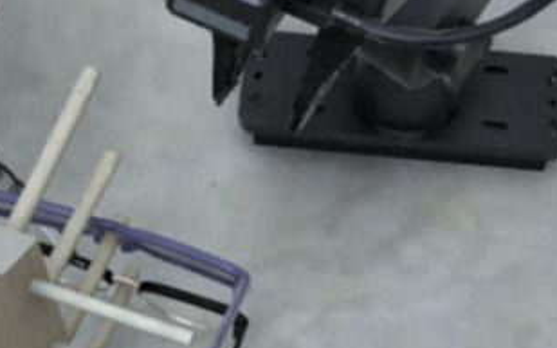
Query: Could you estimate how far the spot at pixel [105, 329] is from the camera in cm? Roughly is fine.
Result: 72cm
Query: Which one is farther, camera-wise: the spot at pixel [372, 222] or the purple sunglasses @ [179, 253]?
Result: the spot at pixel [372, 222]
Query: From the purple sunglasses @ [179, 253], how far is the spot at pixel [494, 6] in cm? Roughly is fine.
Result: 123cm
